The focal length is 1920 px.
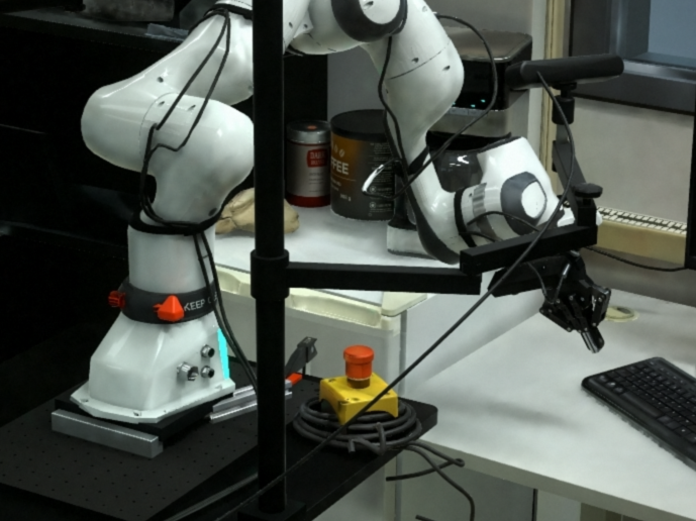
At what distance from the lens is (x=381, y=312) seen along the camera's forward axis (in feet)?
9.954

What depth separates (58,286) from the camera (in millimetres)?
4193

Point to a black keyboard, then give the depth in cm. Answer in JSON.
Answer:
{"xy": [662, 400], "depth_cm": 299.5}

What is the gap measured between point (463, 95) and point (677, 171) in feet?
1.610

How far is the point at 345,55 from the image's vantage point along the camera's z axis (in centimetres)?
362.4

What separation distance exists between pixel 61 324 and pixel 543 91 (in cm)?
132.0

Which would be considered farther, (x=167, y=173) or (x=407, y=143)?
(x=407, y=143)

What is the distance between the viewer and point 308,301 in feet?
10.210

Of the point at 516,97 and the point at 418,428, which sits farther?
the point at 516,97

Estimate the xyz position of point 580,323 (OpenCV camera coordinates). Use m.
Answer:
(0.349, 0.095, 2.883)

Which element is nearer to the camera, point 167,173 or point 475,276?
point 475,276

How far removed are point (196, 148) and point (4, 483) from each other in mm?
468

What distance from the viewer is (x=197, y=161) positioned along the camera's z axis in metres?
2.345

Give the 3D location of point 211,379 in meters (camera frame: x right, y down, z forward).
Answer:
(-0.178, 0.155, 2.499)

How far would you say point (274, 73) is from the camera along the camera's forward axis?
2.062m

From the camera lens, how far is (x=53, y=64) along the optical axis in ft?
13.174

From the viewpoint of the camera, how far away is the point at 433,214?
2.772 m

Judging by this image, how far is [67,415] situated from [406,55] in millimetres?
675
